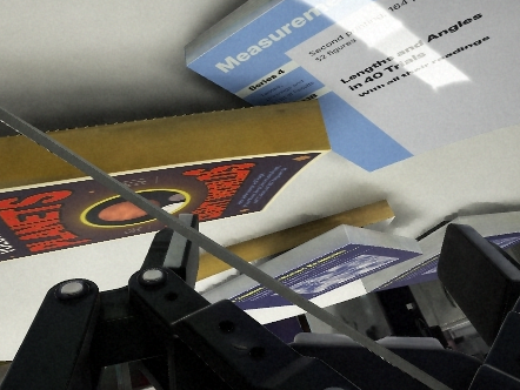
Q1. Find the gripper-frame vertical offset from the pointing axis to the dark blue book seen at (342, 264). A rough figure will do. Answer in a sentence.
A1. In the gripper frame, the vertical correction needed to align with the dark blue book seen at (342, 264) is 19 cm down.

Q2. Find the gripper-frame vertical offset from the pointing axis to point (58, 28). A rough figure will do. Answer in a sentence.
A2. In the gripper frame, the vertical correction needed to align with point (58, 28) is 7 cm up.

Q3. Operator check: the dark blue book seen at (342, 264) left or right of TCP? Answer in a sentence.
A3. To center on the dark blue book seen at (342, 264), the arm must translate right.

